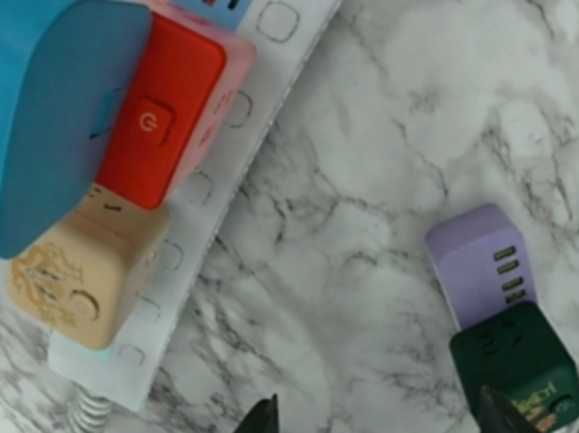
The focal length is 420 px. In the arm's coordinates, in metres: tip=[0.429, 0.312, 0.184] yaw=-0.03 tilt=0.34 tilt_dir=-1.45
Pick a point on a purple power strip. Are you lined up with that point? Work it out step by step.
Purple power strip: pixel (484, 277)
Going straight down, the gripper lands at: (359, 280)
Error right in the image ≈ 0.064 m
Error up in the image ≈ 0.019 m
Image right, in the arm's axes = (cos(yaw), sin(yaw)) = (cos(-0.03), sin(-0.03)) = (1.000, -0.030)
Image up, in the arm's axes = (-sin(yaw), cos(yaw)) = (0.030, 1.000)
Move = error right × image right + error up × image up = 0.064 × (1.000, -0.030) + 0.019 × (0.030, 1.000) = (0.065, 0.017) m
Goal = tip + move = (0.429, 0.312) + (0.065, 0.017) = (0.494, 0.329) m
Length of the move = √(0.065² + 0.017²) = 0.067 m
Lined up (within 0.02 m)? 0.067 ≥ 0.02, so no
